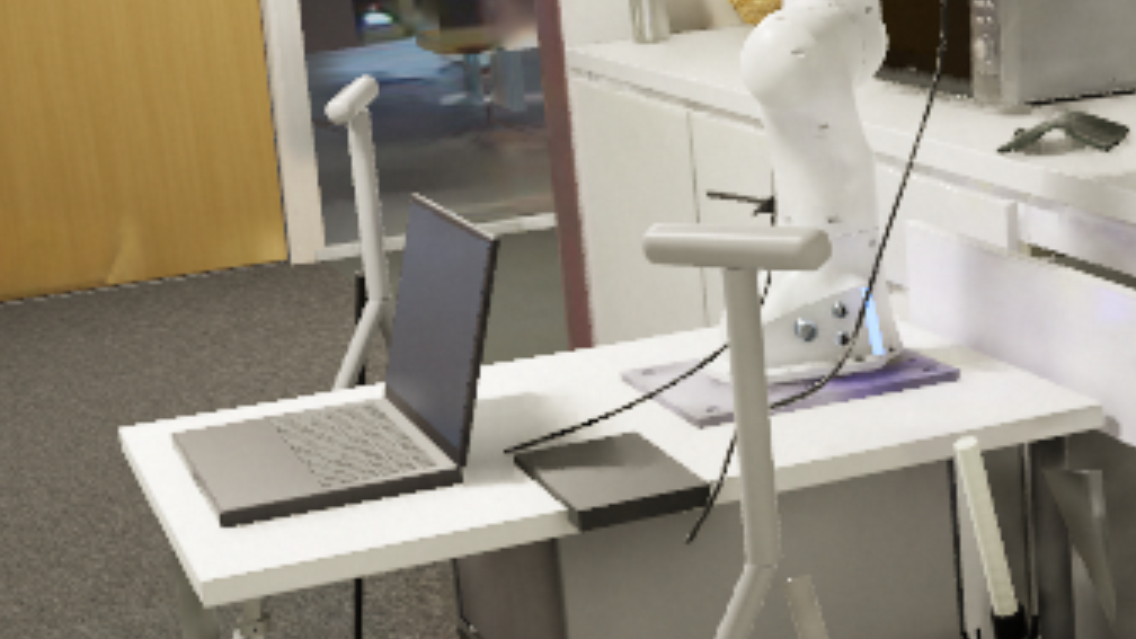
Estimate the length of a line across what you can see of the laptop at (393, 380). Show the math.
Physical size ≈ 31.7 cm
Edge pixels: (249, 523), (493, 283)
Size in pixels = √((493 − 249)² + (523 − 283)²) = 342 px
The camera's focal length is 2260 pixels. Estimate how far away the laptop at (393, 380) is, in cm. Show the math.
Distance from the camera = focal length × physical size / size in pixels = 2260 × 31.7 / 342 = 209.5 cm
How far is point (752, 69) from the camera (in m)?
2.325
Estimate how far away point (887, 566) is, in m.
2.285
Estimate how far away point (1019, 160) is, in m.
2.688
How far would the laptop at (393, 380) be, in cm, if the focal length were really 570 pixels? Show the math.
Distance from the camera = focal length × physical size / size in pixels = 570 × 31.7 / 342 = 52.8 cm
